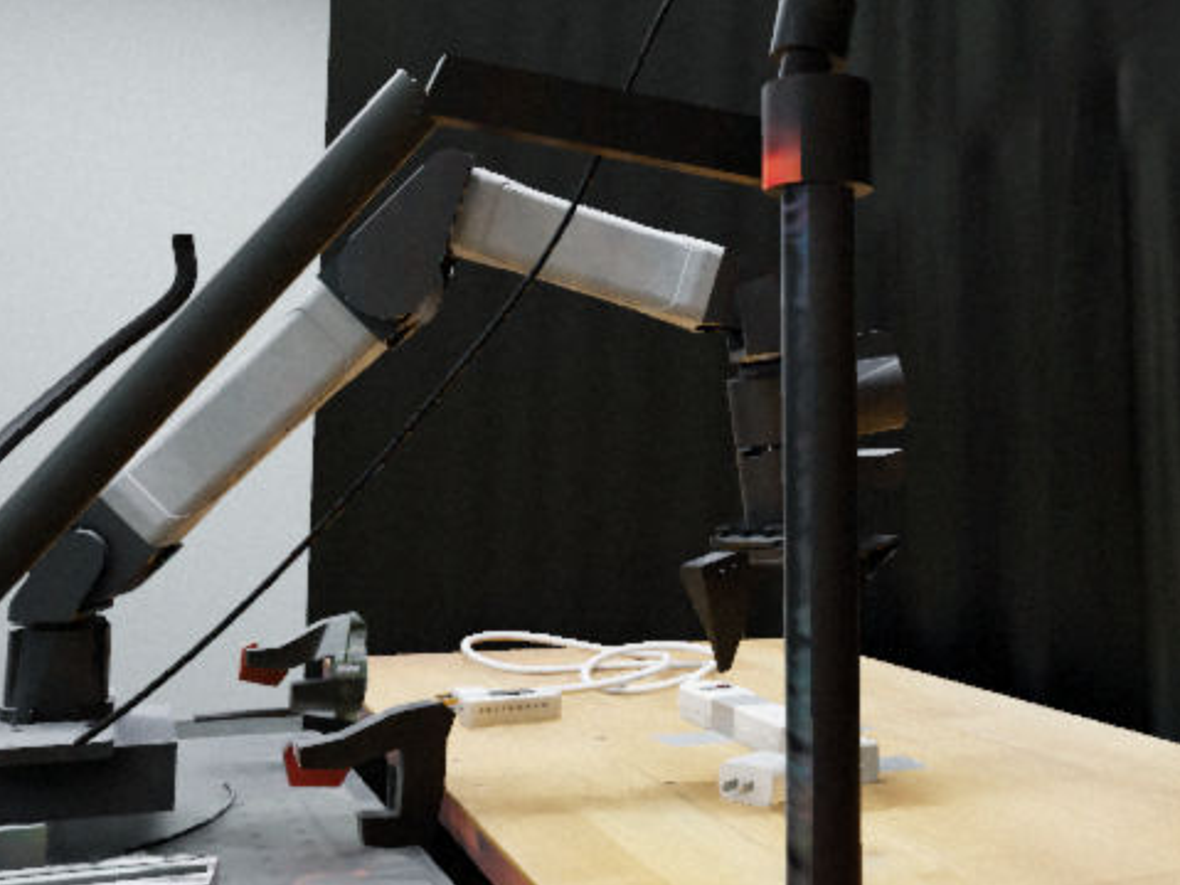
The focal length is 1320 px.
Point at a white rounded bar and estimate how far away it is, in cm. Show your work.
Location: (491, 711)
Edges: (458, 712), (561, 702)
Apparent size = √((561 - 458)² + (712 - 702)²) = 103 px
True size ≈ 8.9 cm
Depth = focal length · true size / apparent size = 1320 · 8.9 / 103 = 114.1 cm
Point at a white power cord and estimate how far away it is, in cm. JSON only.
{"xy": [585, 686], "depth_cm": 124.8}
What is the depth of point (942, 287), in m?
1.52
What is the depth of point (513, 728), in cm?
111.6
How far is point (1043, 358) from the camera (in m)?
1.33
